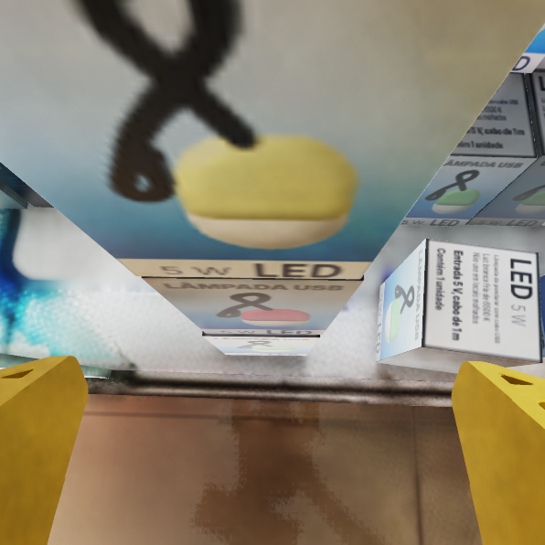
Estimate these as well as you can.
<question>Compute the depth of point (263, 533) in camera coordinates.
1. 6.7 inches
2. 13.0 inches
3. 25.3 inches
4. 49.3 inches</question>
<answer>2</answer>
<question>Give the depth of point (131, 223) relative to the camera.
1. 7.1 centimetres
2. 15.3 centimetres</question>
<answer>1</answer>
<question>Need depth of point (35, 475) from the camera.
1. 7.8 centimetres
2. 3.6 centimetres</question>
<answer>1</answer>
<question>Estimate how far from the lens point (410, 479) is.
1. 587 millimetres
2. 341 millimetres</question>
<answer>2</answer>
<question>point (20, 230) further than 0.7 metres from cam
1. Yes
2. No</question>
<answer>2</answer>
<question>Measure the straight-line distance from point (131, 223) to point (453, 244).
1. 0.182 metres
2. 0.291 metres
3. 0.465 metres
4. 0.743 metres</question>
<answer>1</answer>
